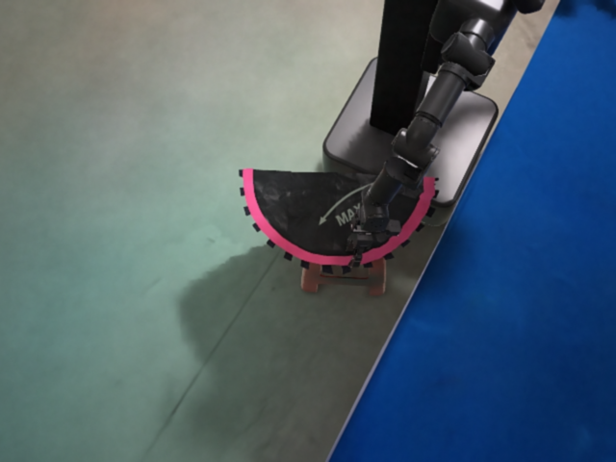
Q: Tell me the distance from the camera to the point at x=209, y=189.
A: 10.0 feet
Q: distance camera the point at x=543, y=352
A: 6.6 feet
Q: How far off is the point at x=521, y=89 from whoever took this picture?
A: 7.7 feet
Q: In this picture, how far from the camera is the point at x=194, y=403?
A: 8.8 feet
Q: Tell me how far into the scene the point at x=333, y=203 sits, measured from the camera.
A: 8.0 feet
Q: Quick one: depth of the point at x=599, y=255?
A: 7.0 feet
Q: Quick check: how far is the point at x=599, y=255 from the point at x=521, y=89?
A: 2.2 feet
